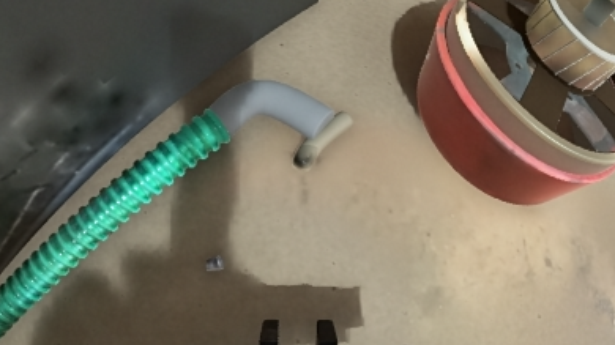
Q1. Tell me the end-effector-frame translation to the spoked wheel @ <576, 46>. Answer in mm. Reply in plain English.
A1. In the end effector's own frame, reaching the spoked wheel @ <576, 46> takes a move of 134 mm to the right, 142 mm up and 8 mm forward.

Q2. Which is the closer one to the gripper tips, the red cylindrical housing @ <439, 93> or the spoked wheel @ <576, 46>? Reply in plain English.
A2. The red cylindrical housing — that one's closer.

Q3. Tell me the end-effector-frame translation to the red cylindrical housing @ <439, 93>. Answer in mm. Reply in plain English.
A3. Using the gripper's own axes, the move from the fingertips to the red cylindrical housing @ <439, 93> is 82 mm to the right, 111 mm up and 69 mm forward.

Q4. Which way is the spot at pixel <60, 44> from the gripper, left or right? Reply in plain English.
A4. Left!

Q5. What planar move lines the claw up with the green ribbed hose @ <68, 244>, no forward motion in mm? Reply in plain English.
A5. I'd say 130 mm to the left and 31 mm up.

